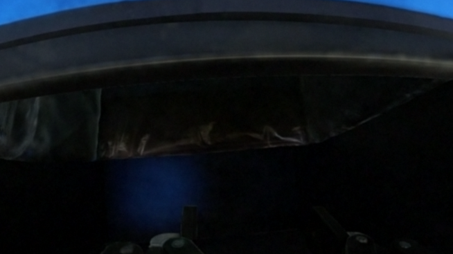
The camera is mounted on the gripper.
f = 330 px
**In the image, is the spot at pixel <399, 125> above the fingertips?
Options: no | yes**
yes

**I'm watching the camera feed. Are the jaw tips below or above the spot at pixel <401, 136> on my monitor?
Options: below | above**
below

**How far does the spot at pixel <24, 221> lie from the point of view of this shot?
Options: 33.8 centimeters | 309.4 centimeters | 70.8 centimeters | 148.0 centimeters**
33.8 centimeters

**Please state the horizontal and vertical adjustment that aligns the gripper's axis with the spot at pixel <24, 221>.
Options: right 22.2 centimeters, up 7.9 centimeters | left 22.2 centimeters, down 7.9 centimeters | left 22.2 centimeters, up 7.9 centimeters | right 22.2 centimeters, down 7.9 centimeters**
left 22.2 centimeters, down 7.9 centimeters

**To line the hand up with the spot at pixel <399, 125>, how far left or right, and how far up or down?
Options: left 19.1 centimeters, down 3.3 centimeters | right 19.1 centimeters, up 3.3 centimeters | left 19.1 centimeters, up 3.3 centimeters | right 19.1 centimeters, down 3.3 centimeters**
right 19.1 centimeters, up 3.3 centimeters

